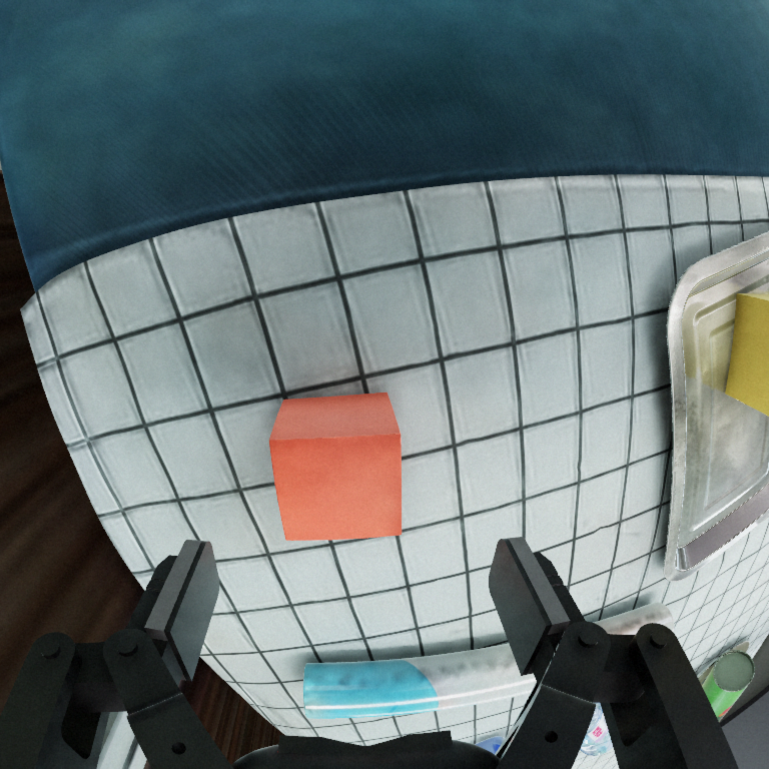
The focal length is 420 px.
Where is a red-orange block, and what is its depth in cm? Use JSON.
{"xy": [347, 484], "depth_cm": 16.1}
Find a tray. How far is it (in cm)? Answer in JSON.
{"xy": [721, 476], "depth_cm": 21.9}
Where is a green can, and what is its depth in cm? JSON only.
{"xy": [726, 656], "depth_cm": 30.0}
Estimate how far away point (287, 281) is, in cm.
18.1
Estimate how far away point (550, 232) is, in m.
0.17
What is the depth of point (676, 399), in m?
0.18
